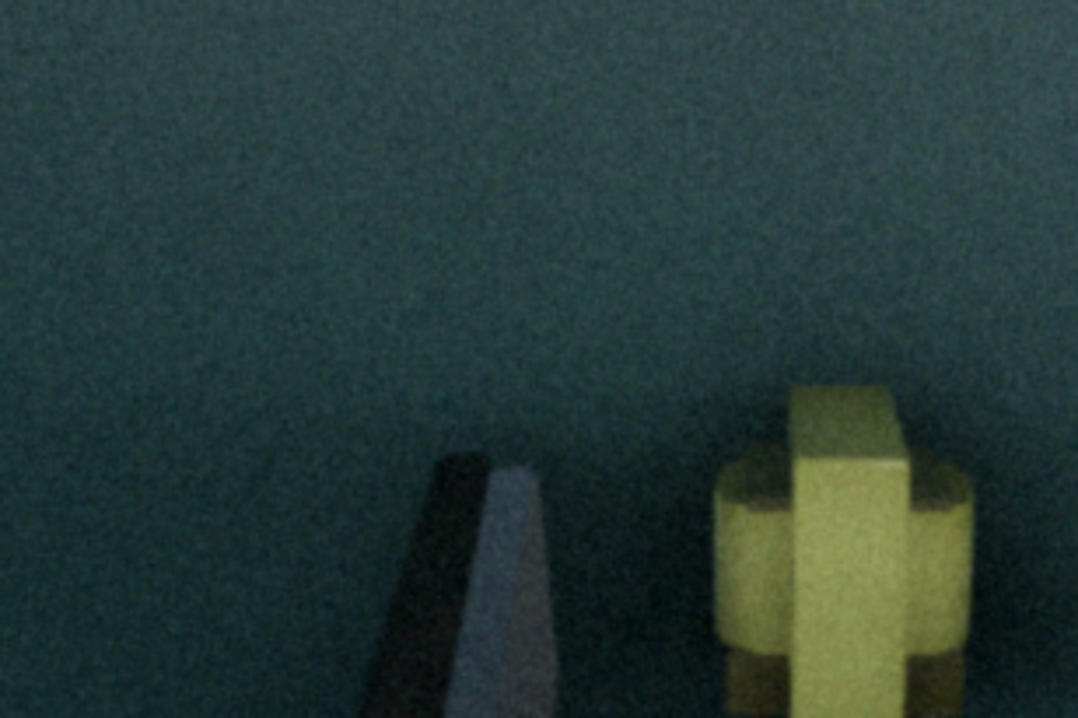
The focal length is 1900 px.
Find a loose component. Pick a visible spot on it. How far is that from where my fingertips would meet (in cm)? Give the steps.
Where the fingertips would meet: pixel (873, 571), depth ≈ 13.9 cm
Loose component: pixel (813, 593), depth ≈ 13.1 cm
Ahead = object depth − fingertip depth = 13.1 − 13.9 = -0.8 cm
Right of the fingertips ≈ -0.4 cm
Down from the fingertips ≈ 0.1 cm
Total distance = √(ahead² + right² + down²) = √((-0.8)² + (-0.4)² + 0.1²) = 0.9 cm
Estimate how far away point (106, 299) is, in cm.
15.2
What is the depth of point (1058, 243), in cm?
15.2
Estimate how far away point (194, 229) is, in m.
0.151
